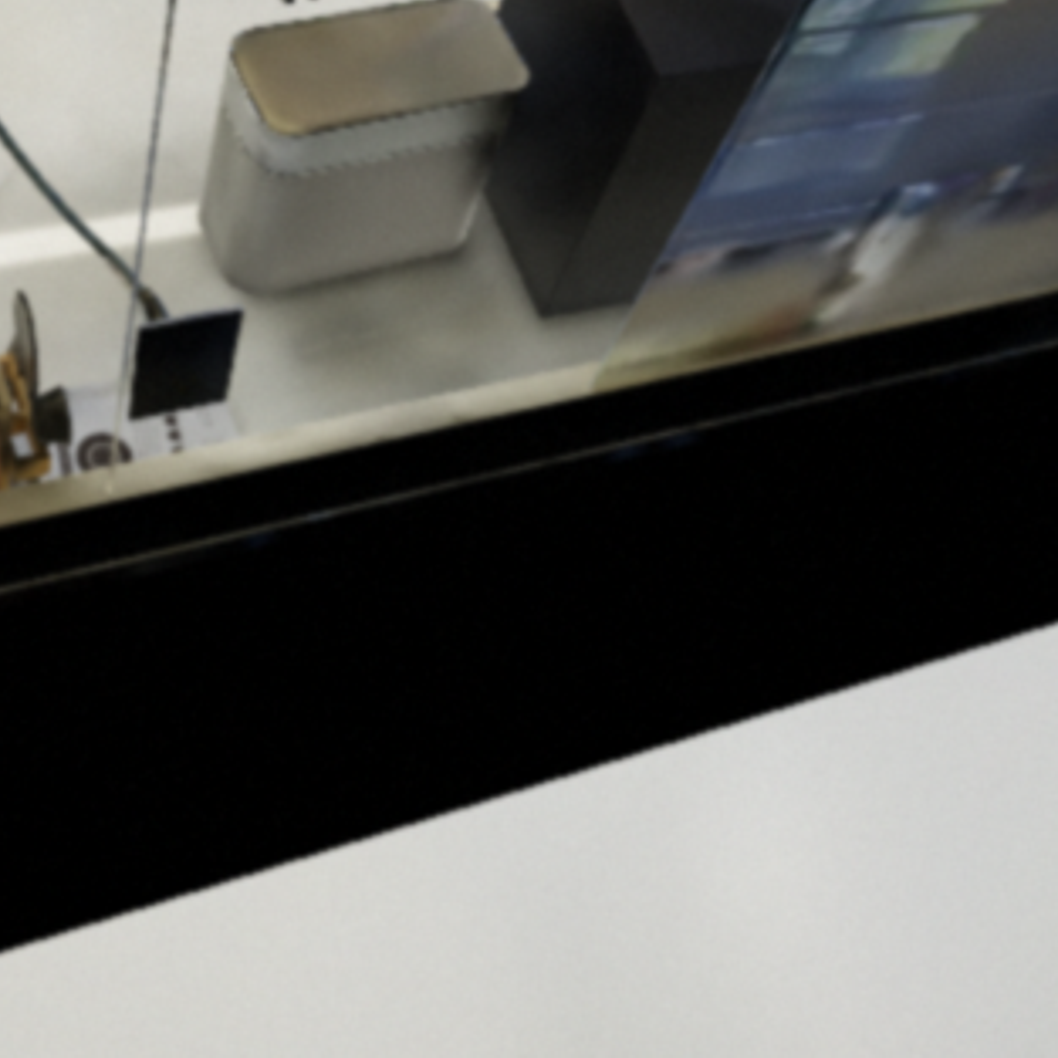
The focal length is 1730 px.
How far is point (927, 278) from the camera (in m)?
1.487
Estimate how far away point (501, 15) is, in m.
1.533
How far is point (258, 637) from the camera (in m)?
1.452
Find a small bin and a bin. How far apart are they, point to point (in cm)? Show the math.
Small bin: at (359, 228), depth ~ 149.9 cm
Bin: at (464, 72), depth ~ 141.4 cm
Difference in the image plane ~ 14.6 cm
Depth difference = 149.9 - 141.4 = 8.5 cm
Total distance = sqrt(difference in the image plane**2 + depth difference**2) = sqrt(14.6**2 + 8.5**2) = 16.9 cm
